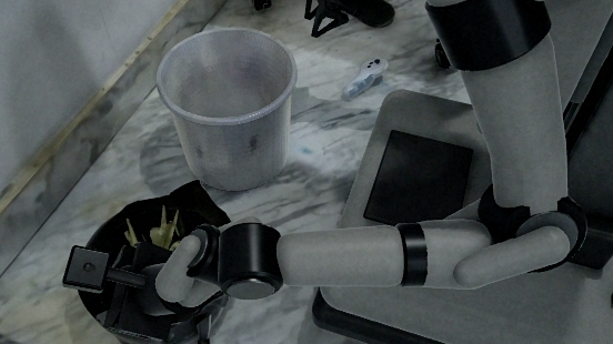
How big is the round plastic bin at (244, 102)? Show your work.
Physical size ≈ 33.5 cm
Edge pixels: (227, 27), (227, 191)
Size in pixels = 191 − 27 = 164 px
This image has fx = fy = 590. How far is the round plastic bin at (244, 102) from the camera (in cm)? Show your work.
Depth = focal length × physical size ÷ size in pixels = 590 × 33.5 ÷ 164 = 120.5 cm
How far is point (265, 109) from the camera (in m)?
1.048
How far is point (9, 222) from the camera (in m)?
1.090
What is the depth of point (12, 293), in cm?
108.7
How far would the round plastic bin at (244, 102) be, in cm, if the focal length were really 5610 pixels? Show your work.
Depth = focal length × physical size ÷ size in pixels = 5610 × 33.5 ÷ 164 = 1145.9 cm
